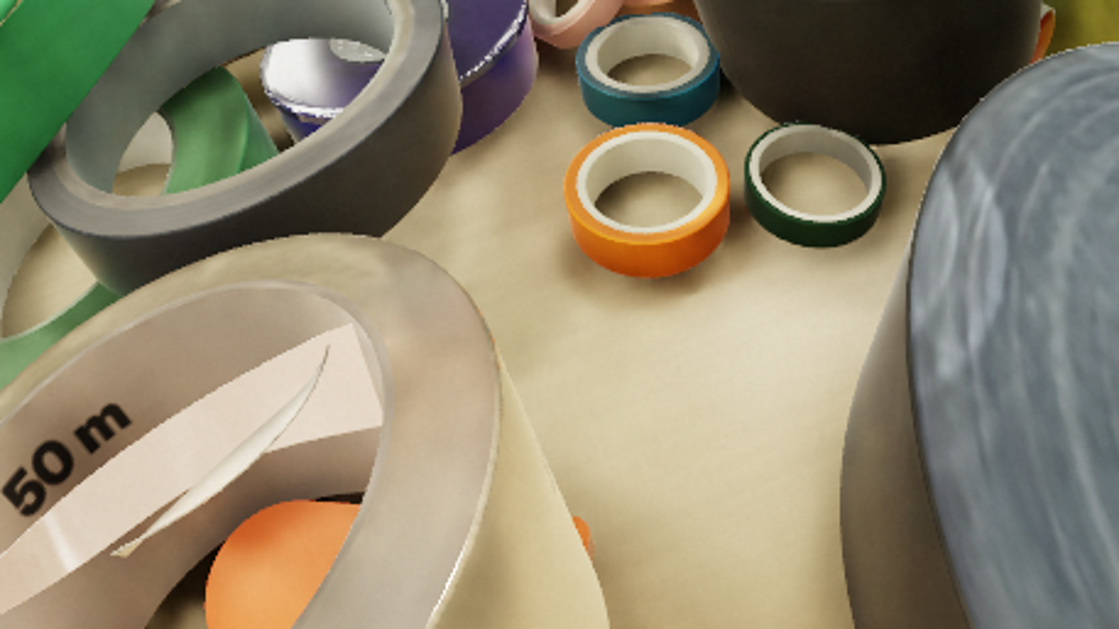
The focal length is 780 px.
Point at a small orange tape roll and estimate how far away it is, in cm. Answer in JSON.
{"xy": [681, 241], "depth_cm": 14.7}
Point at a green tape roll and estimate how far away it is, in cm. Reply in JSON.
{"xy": [96, 13], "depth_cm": 13.6}
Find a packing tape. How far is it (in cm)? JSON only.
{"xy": [59, 537], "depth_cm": 8.4}
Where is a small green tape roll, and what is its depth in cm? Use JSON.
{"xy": [806, 135], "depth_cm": 16.2}
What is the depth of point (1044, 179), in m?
0.096
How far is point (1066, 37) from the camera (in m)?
0.161
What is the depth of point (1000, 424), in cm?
8.0
